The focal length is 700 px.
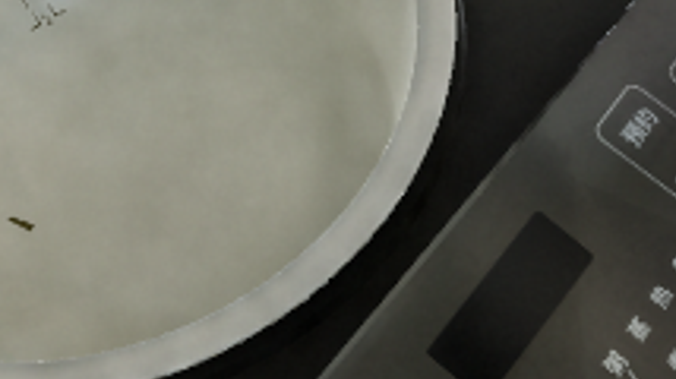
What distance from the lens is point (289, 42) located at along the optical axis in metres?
0.340

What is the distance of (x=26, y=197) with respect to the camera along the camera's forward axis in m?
0.318

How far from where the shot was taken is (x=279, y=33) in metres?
0.341

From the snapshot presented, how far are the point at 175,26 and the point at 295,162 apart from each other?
9.4 cm

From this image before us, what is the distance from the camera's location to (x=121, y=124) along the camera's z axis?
0.334 m

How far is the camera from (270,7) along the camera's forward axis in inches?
13.38

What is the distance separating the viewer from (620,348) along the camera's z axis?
14.4cm

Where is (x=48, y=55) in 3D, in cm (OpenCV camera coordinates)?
(-13.6, -6.2, 34.1)

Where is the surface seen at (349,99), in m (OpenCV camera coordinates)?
(0.005, -0.040, 0.322)

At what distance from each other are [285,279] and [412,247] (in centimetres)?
3.7

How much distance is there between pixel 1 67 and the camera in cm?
33.1

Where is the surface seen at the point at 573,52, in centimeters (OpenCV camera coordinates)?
(7.3, -4.2, 21.8)

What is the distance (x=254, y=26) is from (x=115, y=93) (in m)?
0.073

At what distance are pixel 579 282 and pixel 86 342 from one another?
0.208m

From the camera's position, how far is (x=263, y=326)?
17.2cm

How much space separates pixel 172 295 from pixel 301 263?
0.133 m

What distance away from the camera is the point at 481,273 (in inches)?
5.84

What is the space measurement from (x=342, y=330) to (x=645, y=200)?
81 mm
